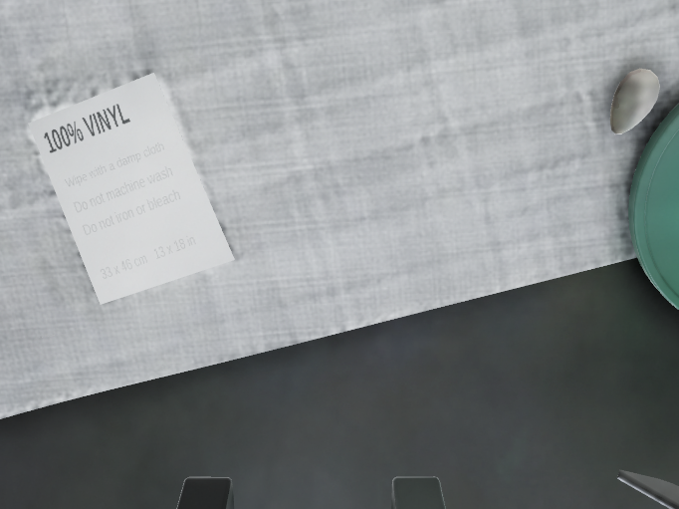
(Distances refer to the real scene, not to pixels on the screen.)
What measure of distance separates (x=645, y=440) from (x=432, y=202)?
0.115 m

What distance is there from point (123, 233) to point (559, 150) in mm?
138

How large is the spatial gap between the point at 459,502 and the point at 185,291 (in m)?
0.123

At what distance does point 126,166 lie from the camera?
271 mm

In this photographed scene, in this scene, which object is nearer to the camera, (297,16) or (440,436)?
(297,16)

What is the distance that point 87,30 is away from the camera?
257 millimetres

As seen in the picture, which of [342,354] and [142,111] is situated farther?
[342,354]

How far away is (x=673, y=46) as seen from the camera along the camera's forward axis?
258 mm

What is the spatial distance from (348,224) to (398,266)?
0.070ft

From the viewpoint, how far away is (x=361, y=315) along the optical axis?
0.288m

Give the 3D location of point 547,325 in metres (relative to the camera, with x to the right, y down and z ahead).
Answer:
(0.068, 0.023, 0.292)

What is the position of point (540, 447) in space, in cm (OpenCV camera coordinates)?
(6.9, 6.6, 30.8)

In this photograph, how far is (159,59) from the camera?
260mm

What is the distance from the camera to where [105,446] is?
30.8 cm

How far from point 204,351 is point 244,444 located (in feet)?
0.127

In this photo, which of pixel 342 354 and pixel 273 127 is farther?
pixel 342 354

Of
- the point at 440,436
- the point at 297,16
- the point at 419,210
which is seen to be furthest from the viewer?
the point at 440,436

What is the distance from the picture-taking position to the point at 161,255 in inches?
11.05

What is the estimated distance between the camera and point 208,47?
25.9 centimetres

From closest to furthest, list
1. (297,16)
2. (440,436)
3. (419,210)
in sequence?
(297,16) → (419,210) → (440,436)

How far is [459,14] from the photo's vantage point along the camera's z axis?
10.04 inches

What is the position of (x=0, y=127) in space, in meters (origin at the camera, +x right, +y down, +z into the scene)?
(-0.103, -0.039, 0.267)

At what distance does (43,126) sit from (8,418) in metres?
0.105
